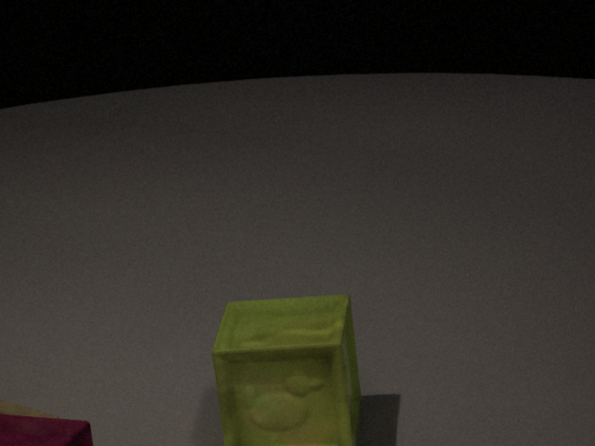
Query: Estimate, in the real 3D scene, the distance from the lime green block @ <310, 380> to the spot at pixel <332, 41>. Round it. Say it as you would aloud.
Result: three feet
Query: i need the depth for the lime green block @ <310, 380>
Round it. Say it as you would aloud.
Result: three feet
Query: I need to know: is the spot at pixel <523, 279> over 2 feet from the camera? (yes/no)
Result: yes
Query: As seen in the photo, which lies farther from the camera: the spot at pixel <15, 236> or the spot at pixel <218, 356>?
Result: the spot at pixel <15, 236>
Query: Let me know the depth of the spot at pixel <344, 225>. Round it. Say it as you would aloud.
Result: four feet
